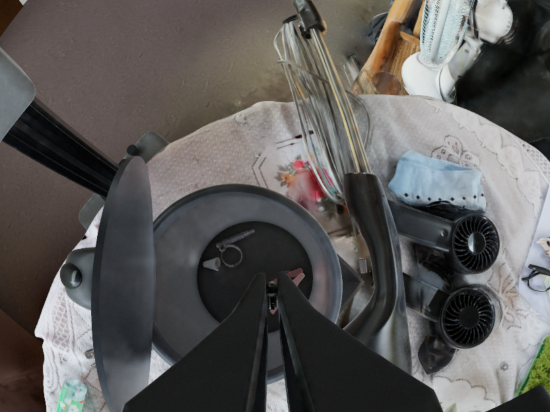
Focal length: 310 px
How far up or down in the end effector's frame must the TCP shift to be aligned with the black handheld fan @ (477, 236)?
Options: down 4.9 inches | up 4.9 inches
down 4.9 inches
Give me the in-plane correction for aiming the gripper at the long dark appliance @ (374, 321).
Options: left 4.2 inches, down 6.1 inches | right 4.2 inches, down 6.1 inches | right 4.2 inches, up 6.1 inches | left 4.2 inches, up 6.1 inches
right 4.2 inches, down 6.1 inches
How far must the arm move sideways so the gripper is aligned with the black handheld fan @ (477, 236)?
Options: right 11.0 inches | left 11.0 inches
right 11.0 inches
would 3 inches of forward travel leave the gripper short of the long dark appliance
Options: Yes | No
Yes
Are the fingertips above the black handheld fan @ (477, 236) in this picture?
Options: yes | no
no
